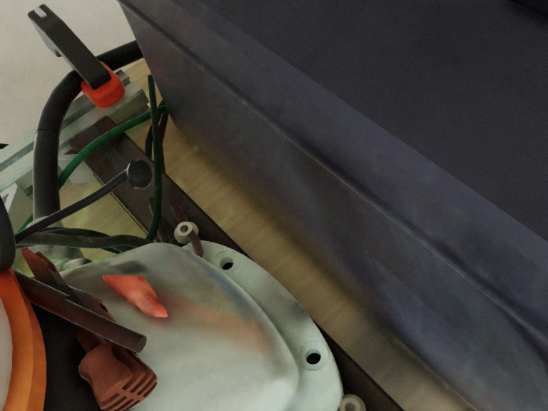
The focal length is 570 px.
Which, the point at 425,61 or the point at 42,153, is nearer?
the point at 425,61

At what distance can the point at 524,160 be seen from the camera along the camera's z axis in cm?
20.8

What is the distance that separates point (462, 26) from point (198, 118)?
8.14 inches

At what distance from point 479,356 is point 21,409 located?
205mm

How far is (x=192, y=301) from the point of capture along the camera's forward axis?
0.266m

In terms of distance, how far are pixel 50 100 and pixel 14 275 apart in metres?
0.272

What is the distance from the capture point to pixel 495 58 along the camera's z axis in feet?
0.778

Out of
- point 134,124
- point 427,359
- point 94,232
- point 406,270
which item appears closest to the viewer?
point 406,270

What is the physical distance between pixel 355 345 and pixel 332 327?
19 mm

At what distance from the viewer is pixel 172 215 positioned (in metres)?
0.396

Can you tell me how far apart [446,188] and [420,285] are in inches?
3.25

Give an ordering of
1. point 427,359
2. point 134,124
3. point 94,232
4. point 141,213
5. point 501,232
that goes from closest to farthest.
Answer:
point 501,232 → point 94,232 → point 427,359 → point 141,213 → point 134,124

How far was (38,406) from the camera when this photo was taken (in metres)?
0.175

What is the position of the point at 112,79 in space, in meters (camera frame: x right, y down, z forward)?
(-0.129, -0.101, 0.459)

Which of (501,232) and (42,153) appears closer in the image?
(501,232)

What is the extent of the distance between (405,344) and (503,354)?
10.0 centimetres

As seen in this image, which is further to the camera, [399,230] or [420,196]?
[399,230]

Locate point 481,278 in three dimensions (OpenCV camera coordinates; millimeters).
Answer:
(82, 29, 227)

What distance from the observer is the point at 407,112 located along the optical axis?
229mm

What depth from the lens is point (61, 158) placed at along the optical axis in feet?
1.463

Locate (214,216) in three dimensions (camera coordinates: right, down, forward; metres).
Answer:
(-0.045, 0.008, 0.437)

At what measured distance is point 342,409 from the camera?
11.64 inches

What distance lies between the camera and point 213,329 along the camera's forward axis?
0.258 m
